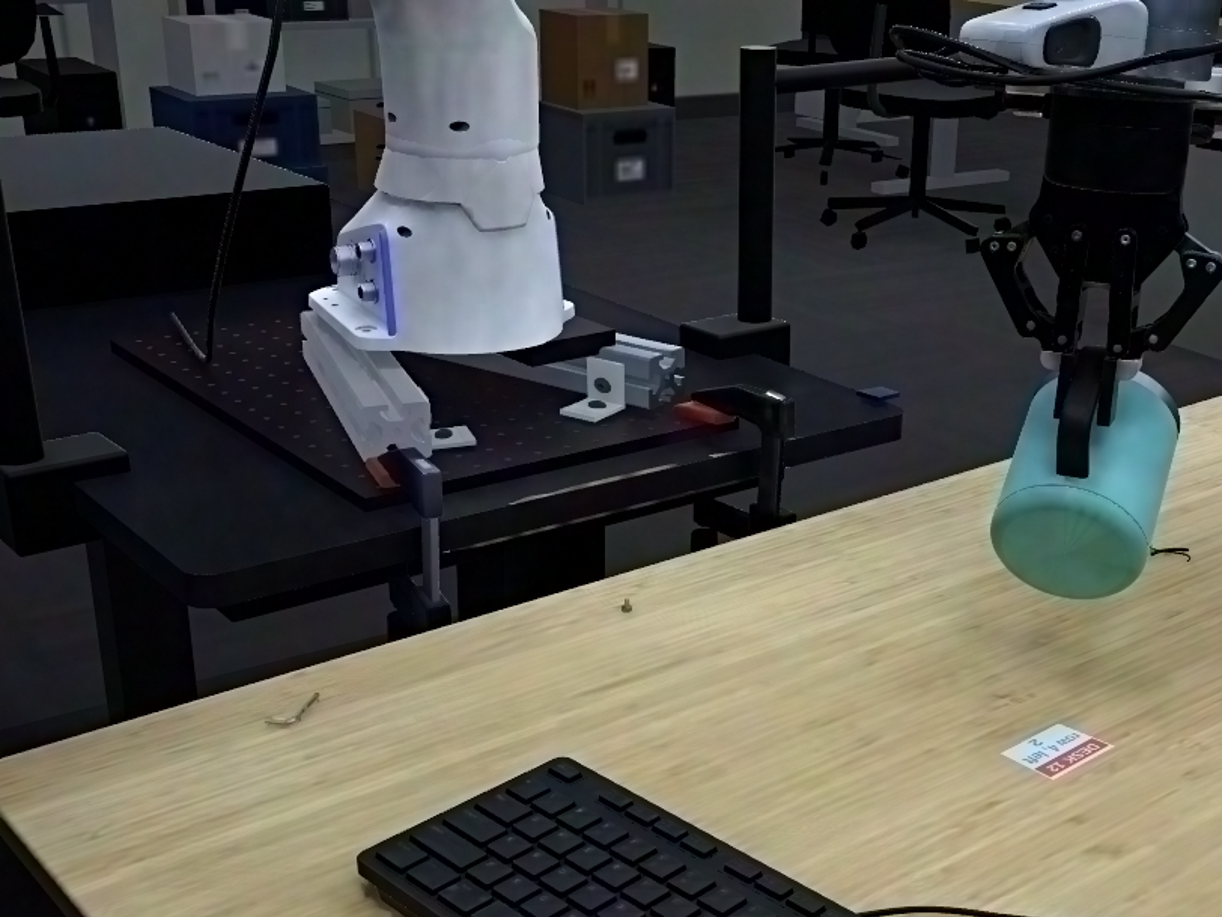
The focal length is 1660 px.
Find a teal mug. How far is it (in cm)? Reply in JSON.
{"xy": [1100, 527], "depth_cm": 91.5}
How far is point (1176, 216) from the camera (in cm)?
87.1
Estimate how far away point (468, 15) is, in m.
1.124
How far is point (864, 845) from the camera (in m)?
0.806
